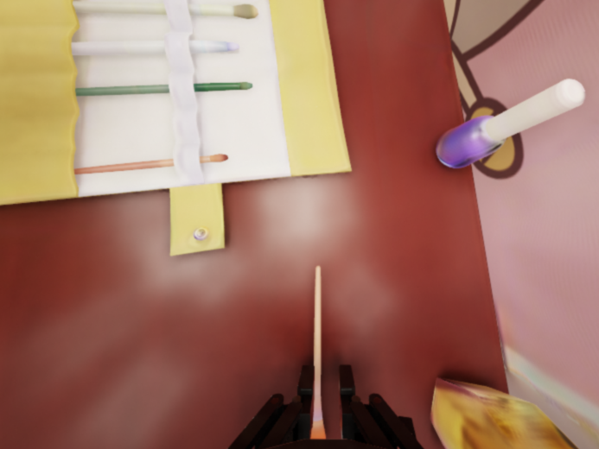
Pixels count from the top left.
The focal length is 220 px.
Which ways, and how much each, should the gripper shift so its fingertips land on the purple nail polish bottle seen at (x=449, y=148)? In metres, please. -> right 0.093 m, up 0.148 m, forward 0.016 m
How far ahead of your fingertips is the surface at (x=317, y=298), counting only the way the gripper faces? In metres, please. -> 0.013 m
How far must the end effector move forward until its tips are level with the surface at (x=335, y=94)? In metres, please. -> 0.015 m
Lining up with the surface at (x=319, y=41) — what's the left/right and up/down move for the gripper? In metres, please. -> left 0.006 m, up 0.235 m
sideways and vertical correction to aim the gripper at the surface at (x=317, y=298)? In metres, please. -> left 0.006 m, up 0.042 m
